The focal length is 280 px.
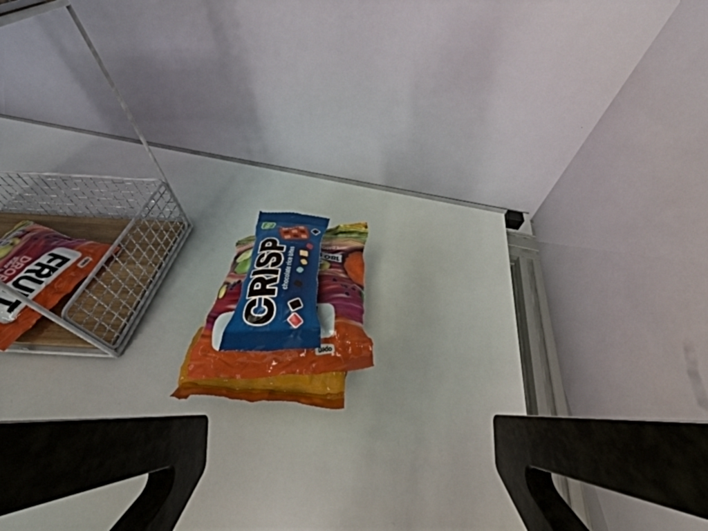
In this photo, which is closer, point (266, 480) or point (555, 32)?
point (266, 480)

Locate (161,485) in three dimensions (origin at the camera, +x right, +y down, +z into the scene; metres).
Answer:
(-0.042, 0.048, 0.061)

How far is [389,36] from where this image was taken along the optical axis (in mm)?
336

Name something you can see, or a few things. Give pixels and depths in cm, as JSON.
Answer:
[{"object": "blue candy bag", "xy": [268, 323], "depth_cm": 18.3}, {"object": "white wire shelf", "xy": [89, 352], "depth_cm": 28.5}]

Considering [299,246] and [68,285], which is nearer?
[299,246]

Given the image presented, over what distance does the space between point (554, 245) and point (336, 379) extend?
1.193 feet

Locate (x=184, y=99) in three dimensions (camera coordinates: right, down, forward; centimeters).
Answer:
(-28.9, -28.2, 47.0)

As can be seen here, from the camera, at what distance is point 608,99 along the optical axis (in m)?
0.328

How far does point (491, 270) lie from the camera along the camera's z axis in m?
0.374

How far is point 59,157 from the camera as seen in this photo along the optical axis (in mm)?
501

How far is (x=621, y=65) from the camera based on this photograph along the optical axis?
0.995 ft

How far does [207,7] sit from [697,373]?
62.1 centimetres

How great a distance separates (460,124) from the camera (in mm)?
389

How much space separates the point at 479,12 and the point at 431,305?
1.078ft

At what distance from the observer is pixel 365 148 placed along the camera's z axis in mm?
454

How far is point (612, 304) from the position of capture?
276 mm

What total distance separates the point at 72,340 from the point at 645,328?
0.542 m

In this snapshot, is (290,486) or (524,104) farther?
(524,104)
